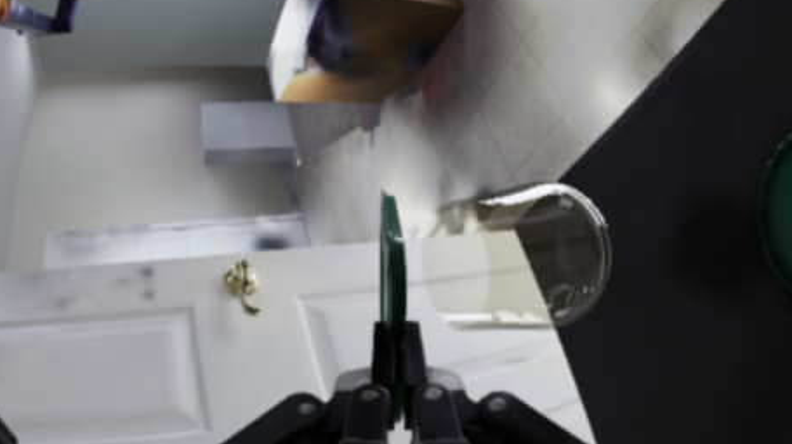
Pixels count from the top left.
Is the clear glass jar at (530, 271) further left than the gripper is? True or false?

false

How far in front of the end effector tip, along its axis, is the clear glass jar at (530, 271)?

5.3 centimeters forward.

